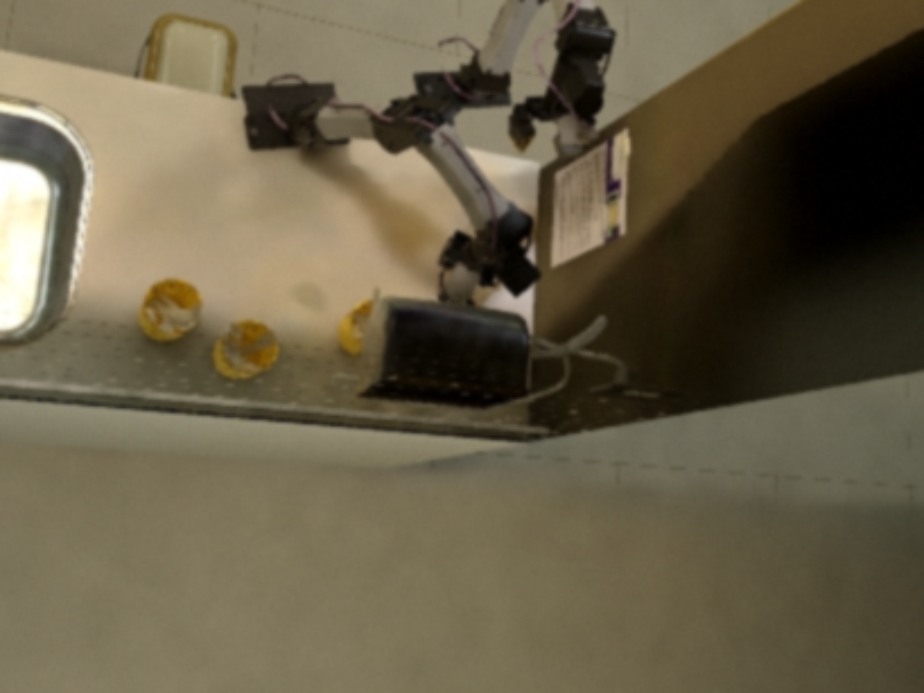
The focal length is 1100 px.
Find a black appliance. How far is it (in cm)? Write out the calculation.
Location: (443, 341)
Opposite edges: (364, 345), (528, 360)
Span in the image = √((528 − 364)² + (360 − 345)²) = 165 px
Actual span ≈ 25.0 cm
Depth = focal length × actual span ÷ span in the image = 1100 × 25.0 ÷ 165 = 166.7 cm
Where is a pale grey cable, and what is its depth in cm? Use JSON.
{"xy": [586, 335], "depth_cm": 180.9}
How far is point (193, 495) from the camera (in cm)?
276.0
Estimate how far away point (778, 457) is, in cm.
364.5
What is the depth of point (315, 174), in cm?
214.3
